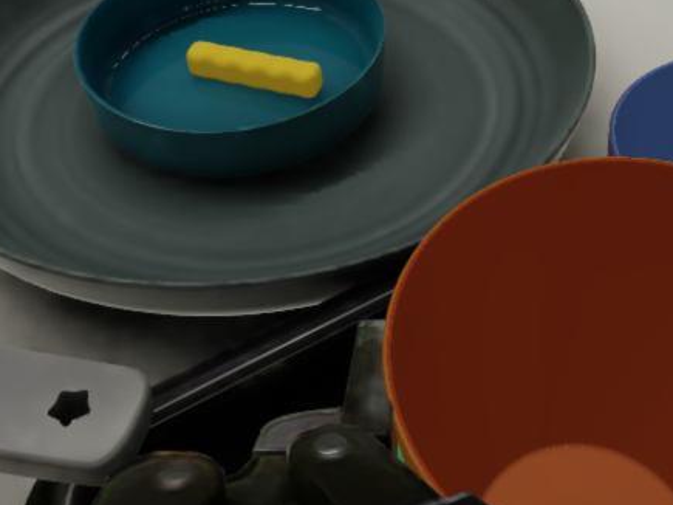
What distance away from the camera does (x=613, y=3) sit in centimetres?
41.0

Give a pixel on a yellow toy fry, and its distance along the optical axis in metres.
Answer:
(237, 67), 0.353 metres

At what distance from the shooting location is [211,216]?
0.318 m

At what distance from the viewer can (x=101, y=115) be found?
33.0 cm

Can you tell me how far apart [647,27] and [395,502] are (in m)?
0.341

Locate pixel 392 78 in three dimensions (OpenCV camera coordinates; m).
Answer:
(0.022, -0.069, 0.367)

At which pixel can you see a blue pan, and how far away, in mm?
(215, 138), 311 mm

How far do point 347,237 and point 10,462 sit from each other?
5.73 inches

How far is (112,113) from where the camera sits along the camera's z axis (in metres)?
0.321

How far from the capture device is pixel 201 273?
297 millimetres

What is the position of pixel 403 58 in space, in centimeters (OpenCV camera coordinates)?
(2.7, -7.9, 37.6)

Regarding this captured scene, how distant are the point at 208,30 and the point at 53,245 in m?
0.124

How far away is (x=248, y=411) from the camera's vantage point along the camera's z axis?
9.69 inches

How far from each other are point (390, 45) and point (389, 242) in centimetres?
11.7

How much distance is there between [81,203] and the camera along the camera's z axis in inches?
12.82

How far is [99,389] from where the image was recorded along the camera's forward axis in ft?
0.618
